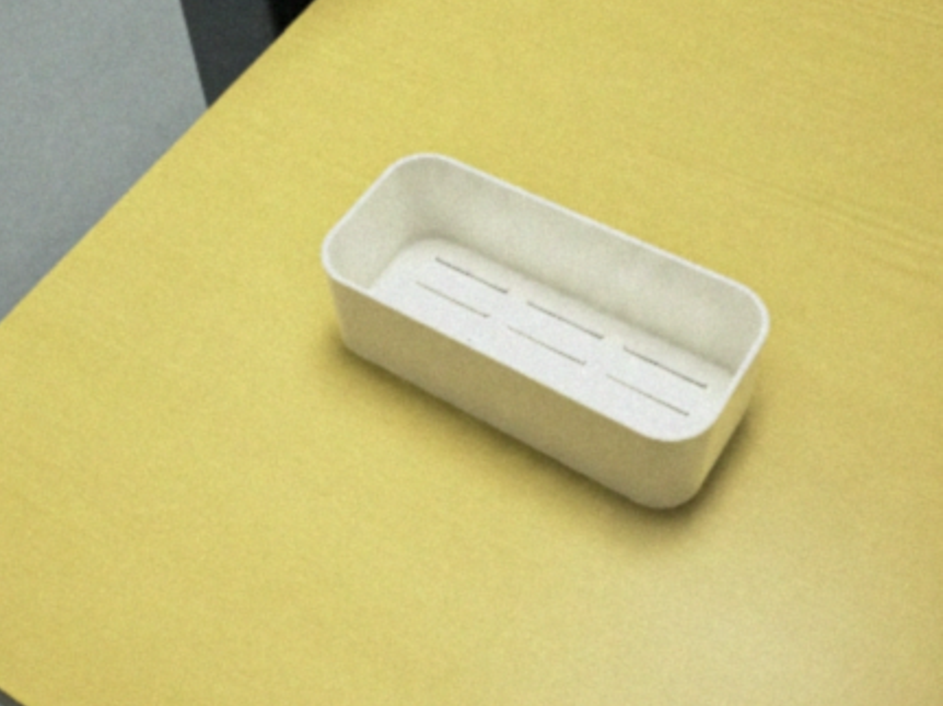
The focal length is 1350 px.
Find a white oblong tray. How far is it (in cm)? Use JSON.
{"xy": [473, 250], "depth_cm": 54.7}
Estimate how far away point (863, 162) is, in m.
0.567
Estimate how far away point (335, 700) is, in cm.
42.9
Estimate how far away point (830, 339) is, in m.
0.507
